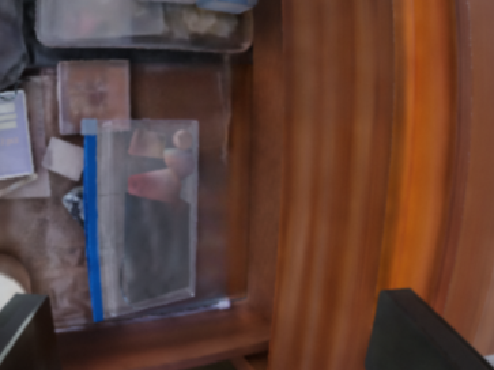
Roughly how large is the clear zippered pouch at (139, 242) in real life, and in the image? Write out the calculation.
Physical span: about 19.0 cm
Edge pixels: (139, 120), (139, 310)
Apparent span = 310 - 120 = 190 px
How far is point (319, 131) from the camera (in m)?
0.261
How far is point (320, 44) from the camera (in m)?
0.247
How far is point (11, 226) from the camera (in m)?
0.362
